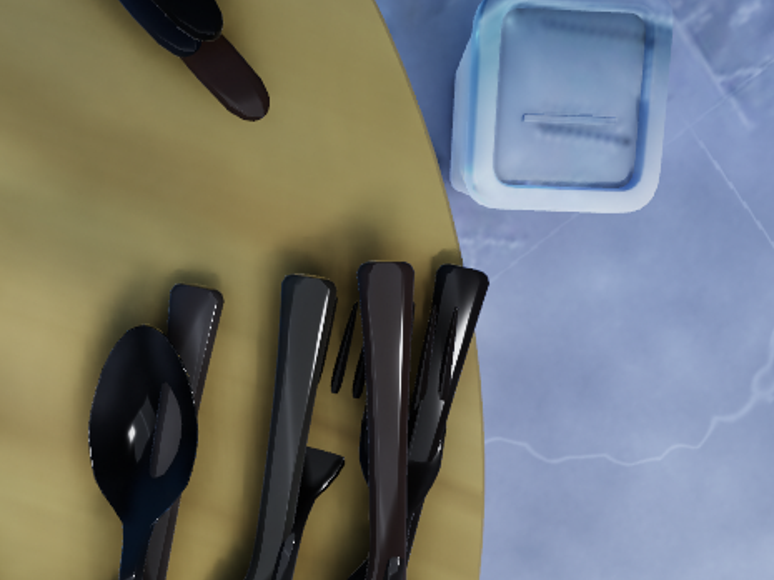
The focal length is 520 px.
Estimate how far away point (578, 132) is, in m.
0.61
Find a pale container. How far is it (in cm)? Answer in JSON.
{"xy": [548, 122], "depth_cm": 60.2}
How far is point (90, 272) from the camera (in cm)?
13.4
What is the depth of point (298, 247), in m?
0.13
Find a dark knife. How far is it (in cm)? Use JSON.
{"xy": [378, 319], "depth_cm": 12.4}
